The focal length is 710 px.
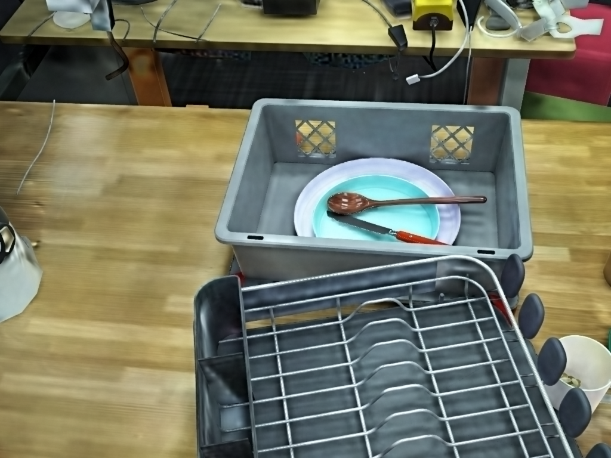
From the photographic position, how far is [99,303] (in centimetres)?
99.6

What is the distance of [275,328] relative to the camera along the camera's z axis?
0.887 m

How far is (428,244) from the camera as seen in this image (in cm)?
87.1

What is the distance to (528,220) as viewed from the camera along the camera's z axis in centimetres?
88.7

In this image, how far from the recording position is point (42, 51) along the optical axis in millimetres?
1836

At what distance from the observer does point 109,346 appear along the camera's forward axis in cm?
94.6

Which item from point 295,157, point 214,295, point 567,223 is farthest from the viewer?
point 295,157

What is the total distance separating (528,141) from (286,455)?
2.212 feet

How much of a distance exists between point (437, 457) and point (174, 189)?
0.598 meters

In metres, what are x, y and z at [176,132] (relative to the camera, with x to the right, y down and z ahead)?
(-0.225, -0.169, 1.244)

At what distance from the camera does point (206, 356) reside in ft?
2.625

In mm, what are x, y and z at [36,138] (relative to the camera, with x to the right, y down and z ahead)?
(-477, -160, 1258)

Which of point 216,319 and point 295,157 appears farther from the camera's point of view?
point 295,157

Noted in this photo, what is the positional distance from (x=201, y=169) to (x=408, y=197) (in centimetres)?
34.5

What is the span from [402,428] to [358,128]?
477 millimetres

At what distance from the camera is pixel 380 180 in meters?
1.099

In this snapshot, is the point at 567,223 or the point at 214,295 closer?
the point at 214,295

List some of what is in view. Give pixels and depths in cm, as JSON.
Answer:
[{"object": "dish rack", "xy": [218, 321], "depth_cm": 85.9}, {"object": "wooden spoon", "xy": [341, 204], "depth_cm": 107.9}, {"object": "knife", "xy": [405, 238], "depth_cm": 99.7}]
